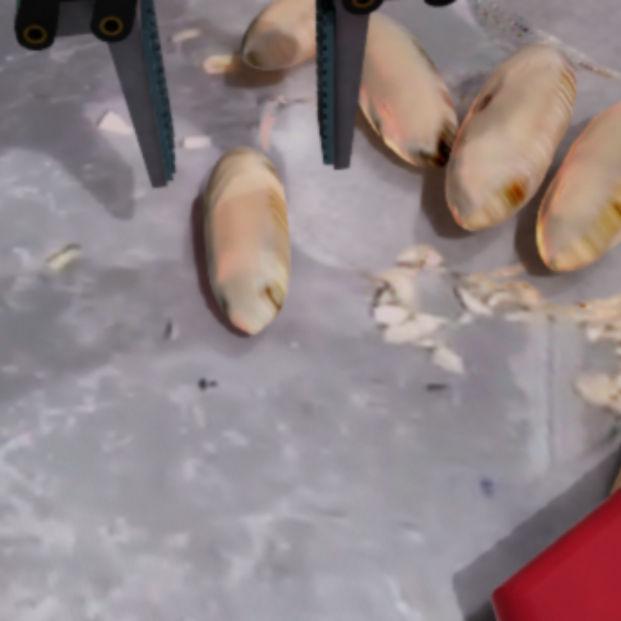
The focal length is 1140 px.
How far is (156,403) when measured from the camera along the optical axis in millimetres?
368

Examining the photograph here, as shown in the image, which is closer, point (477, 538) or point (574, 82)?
point (477, 538)

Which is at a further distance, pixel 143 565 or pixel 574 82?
pixel 574 82

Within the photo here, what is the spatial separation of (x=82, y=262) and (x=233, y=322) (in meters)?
0.07

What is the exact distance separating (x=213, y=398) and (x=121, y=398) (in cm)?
3.0

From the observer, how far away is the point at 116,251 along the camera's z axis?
16.00 inches

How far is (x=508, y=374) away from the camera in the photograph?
1.226 feet

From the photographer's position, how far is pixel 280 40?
1.454 ft

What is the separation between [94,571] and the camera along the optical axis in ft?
1.09

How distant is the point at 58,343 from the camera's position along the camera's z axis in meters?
0.38

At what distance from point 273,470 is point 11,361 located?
0.322 feet

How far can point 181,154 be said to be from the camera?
43.4 centimetres

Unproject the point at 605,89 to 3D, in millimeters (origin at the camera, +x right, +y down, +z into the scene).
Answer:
(109, -82, 449)

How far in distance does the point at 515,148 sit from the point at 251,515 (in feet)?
0.49

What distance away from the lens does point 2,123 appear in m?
0.45

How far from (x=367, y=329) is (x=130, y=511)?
0.328 feet

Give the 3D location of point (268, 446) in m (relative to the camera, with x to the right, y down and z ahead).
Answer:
(-0.013, 0.043, 0.359)

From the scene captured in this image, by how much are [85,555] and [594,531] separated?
5.70 inches

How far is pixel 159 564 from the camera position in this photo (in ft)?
1.10

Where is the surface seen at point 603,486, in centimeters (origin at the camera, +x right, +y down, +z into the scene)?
(8.6, 5.2, 35.0)
